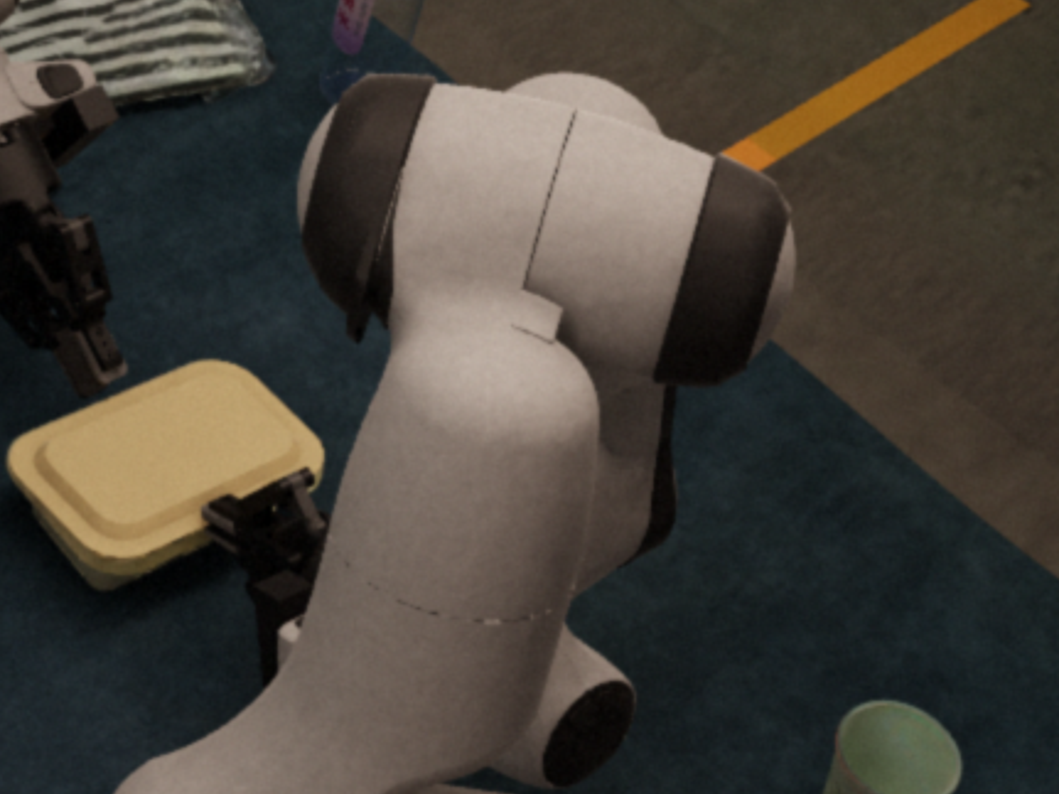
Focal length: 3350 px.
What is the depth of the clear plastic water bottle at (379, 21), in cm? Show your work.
Physical size ≈ 5.8 cm
Opposite edges: (337, 9), (415, 32)
Apparent size = √((415 − 337)² + (32 − 9)²) = 81 px
Depth = focal length × physical size / apparent size = 3350 × 5.8 / 81 = 239.9 cm
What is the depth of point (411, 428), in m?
1.404
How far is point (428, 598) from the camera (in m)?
1.420
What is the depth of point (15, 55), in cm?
240.0
